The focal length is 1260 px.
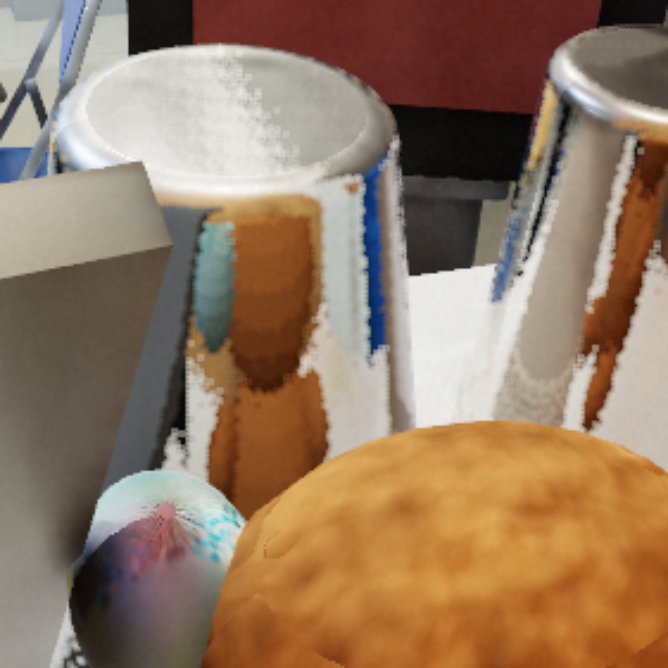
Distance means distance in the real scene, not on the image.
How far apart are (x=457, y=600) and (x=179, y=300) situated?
7.6 cm

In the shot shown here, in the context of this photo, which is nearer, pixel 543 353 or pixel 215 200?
pixel 215 200

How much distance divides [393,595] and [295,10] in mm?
624

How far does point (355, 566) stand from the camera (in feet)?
0.460

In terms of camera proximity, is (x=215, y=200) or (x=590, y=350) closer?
(x=215, y=200)

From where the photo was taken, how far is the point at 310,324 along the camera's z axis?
19.9 centimetres

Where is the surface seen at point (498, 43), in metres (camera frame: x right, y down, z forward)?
(0.096, -0.170, 0.730)

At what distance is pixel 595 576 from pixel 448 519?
0.68 inches

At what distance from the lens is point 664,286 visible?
9.63 inches

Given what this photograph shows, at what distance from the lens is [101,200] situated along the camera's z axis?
9.6cm

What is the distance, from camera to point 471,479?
0.146 meters

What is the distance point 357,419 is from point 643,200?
0.070 metres

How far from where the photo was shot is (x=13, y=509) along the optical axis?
13.3 cm

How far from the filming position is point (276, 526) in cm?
15.0

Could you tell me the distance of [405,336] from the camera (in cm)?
22.4

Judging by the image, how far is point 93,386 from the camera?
0.113 m

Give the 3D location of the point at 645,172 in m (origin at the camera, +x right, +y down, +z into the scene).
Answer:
(0.058, -0.030, 0.233)

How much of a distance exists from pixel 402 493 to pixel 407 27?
614mm

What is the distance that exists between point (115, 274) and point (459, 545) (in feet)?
0.197

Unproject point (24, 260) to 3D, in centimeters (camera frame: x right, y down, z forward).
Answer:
(-2.3, -0.5, 9.2)
